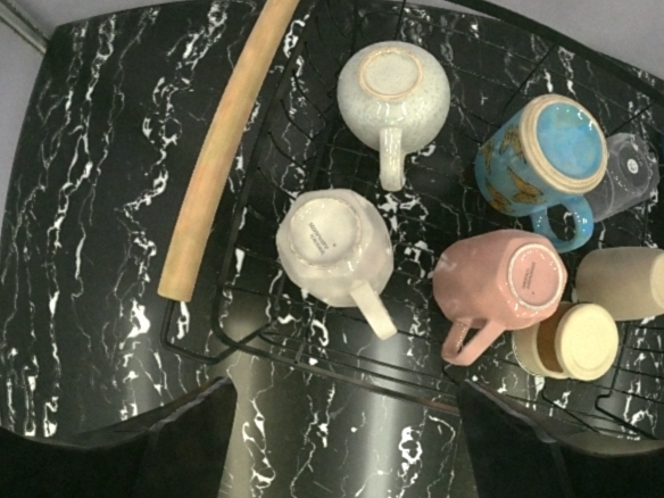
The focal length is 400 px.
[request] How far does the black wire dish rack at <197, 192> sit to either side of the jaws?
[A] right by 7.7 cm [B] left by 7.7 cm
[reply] B
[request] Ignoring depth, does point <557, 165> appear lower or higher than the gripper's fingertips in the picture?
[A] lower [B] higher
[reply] B
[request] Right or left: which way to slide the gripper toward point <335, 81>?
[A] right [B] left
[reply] B
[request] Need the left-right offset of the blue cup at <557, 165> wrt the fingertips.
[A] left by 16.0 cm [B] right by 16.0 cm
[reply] B
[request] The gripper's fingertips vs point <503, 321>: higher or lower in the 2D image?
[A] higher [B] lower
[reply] B
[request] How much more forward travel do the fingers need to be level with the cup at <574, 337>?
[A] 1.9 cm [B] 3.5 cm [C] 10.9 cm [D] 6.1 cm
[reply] C
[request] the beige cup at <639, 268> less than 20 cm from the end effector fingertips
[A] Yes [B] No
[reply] B
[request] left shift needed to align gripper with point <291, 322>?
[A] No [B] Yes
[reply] B
